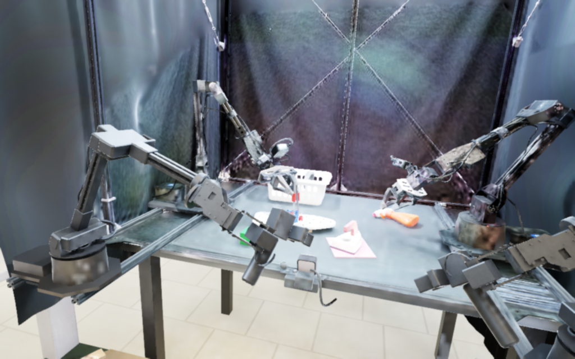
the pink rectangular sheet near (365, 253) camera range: 36.2 inches.
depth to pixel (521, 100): 43.3 inches.
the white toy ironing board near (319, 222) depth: 42.1 inches.
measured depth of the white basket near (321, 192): 51.4 inches.
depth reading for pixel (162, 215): 45.1 inches.
